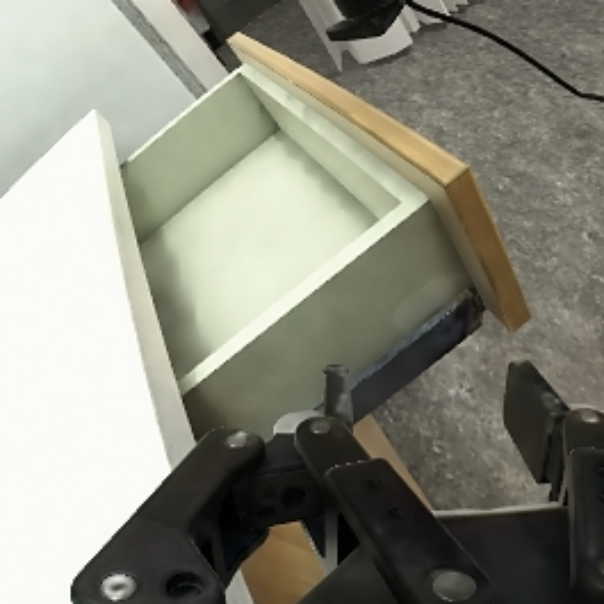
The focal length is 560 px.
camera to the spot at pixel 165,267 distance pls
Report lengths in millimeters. approximately 621 mm
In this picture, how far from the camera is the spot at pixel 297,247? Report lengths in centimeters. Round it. approximately 52 cm
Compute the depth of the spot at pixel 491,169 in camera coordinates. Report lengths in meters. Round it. approximately 1.47 m
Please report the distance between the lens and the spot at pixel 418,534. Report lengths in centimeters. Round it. approximately 8 cm
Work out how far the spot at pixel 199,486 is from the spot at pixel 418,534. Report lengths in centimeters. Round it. approximately 4 cm
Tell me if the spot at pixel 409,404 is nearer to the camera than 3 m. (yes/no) yes
